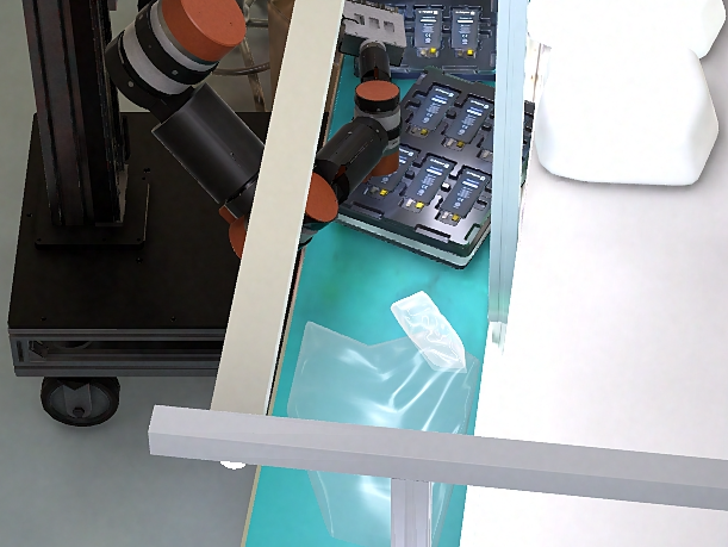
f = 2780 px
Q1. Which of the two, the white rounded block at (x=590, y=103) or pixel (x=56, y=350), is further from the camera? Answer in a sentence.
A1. In terms of distance to the camera, between the white rounded block at (x=590, y=103) and pixel (x=56, y=350) the larger belongs to pixel (x=56, y=350).

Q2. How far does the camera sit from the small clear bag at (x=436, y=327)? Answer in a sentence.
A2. The small clear bag at (x=436, y=327) lies at roughly 13.6 ft from the camera.

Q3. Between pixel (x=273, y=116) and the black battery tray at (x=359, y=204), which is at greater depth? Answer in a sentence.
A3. Of pixel (x=273, y=116) and the black battery tray at (x=359, y=204), the one with the larger depth is the black battery tray at (x=359, y=204).

